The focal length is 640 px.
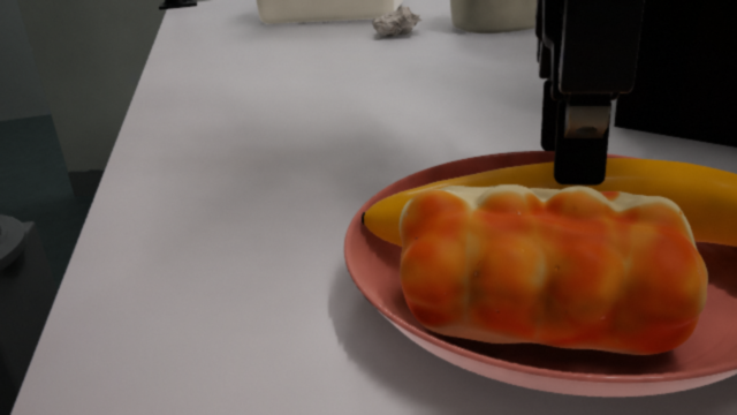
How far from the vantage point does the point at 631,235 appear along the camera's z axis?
8.66 inches

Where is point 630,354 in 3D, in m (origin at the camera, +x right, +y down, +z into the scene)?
(0.099, 0.056, 0.242)

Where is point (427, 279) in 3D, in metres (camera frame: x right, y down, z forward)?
(0.021, 0.026, 0.228)

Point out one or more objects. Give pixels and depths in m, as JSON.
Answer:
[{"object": "crumpled paper", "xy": [393, 24], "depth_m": 0.847}]

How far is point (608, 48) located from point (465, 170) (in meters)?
0.14

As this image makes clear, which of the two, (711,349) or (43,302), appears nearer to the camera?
(711,349)

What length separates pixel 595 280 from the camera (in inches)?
8.43

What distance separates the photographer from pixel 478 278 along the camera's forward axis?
22.6 cm

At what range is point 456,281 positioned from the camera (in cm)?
22.8

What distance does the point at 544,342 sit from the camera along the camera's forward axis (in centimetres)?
24.0

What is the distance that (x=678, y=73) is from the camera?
0.44 m

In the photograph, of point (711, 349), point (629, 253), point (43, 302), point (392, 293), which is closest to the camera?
point (629, 253)

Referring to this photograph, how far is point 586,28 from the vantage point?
23.8cm

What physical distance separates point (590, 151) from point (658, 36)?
209 millimetres

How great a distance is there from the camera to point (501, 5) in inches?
32.04

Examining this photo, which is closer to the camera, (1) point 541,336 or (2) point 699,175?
(1) point 541,336

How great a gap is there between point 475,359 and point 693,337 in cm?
9.9

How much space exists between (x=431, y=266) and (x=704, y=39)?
30.6 centimetres
